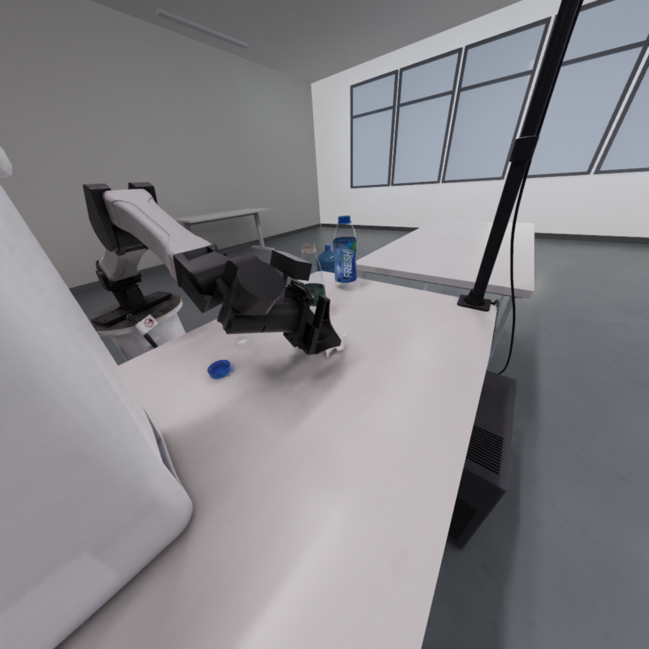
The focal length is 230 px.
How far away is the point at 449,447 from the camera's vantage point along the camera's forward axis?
0.942 feet

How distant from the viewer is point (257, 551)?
0.710 feet

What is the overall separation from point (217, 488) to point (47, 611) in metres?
0.127

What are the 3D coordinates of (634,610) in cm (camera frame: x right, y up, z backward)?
(84.4, -78.1, -62.1)

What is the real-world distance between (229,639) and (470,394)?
0.374 m

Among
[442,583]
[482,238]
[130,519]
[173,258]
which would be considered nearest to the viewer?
[130,519]

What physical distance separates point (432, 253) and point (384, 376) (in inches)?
32.19

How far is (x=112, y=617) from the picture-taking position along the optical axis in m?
0.188

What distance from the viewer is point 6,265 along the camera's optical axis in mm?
110

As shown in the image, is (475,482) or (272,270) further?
(475,482)

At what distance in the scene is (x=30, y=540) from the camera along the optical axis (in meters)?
0.142

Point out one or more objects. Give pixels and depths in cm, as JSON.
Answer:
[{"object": "plastic bottle", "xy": [343, 244], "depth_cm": 64.5}]

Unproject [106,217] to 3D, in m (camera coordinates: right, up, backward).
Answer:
(-0.358, 0.177, -0.375)

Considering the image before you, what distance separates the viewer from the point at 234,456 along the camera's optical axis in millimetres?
295

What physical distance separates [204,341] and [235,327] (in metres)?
0.264

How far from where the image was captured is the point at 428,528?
0.223 m

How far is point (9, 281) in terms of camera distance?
0.363 feet

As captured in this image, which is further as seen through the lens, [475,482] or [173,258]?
[475,482]
